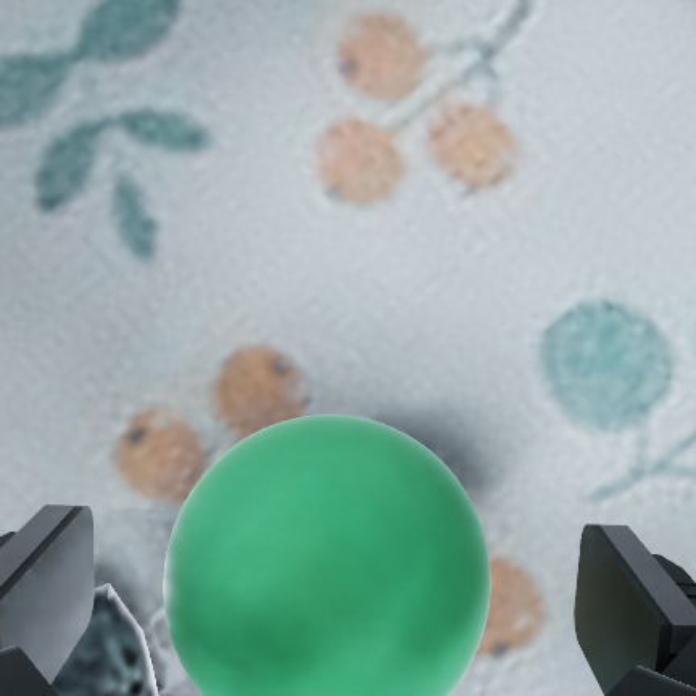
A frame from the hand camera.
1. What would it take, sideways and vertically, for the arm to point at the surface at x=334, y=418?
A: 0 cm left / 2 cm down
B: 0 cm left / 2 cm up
B
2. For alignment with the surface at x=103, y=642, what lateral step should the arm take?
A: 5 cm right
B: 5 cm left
B
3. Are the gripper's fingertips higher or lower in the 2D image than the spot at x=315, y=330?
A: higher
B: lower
B
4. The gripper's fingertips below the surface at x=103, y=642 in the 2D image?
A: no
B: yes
A
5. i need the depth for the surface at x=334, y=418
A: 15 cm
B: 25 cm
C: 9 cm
A
